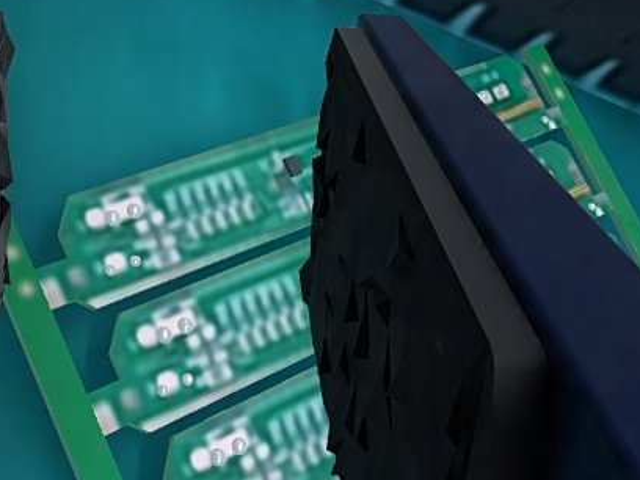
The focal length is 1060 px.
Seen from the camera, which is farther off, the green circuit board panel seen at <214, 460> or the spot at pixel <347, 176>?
The green circuit board panel seen at <214, 460>
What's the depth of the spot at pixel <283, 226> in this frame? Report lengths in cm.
About 15.6 cm
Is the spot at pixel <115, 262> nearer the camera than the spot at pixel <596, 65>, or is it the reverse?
The spot at pixel <115, 262>
